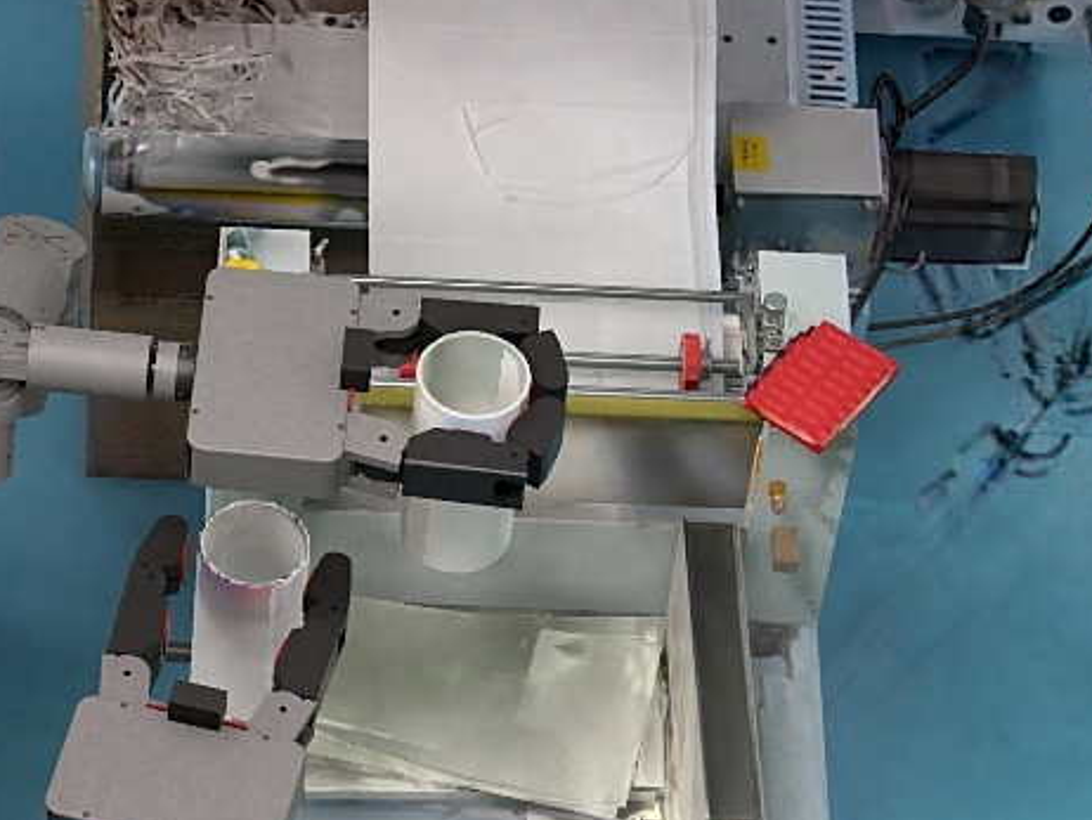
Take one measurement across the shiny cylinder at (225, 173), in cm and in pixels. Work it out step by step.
Real size ~ 7.8 cm
Edges: (223, 221), (228, 132)
Size in pixels = sqrt((228 - 223)**2 + (221 - 132)**2) = 89 px
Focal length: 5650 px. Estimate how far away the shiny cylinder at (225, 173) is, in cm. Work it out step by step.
Depth = focal length * real size / size in pixels = 5650 * 7.8 / 89 = 495.2 cm
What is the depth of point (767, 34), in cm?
520.2
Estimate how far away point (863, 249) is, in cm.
498.4
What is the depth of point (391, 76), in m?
4.731
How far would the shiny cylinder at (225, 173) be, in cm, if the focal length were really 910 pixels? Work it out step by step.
Depth = focal length * real size / size in pixels = 910 * 7.8 / 89 = 79.8 cm
